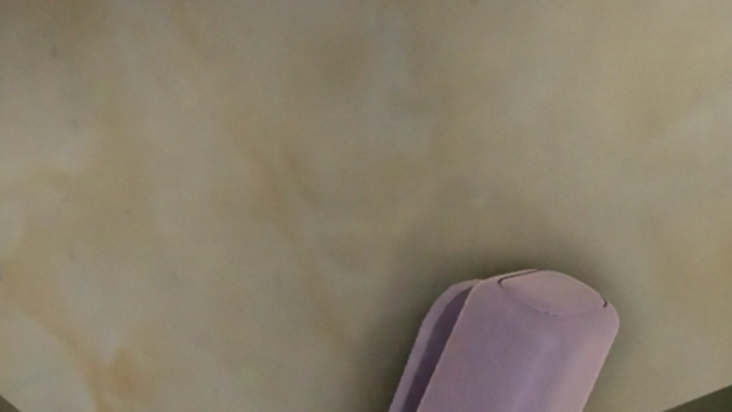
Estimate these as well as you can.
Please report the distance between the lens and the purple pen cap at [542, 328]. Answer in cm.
14.9

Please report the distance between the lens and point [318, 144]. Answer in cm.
17.1

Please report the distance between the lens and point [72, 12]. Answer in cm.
17.1

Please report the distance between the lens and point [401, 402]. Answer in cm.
16.2

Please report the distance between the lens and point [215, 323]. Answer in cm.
17.9

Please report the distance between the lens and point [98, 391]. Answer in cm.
18.4

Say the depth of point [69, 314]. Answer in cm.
18.2

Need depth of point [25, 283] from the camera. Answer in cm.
18.1

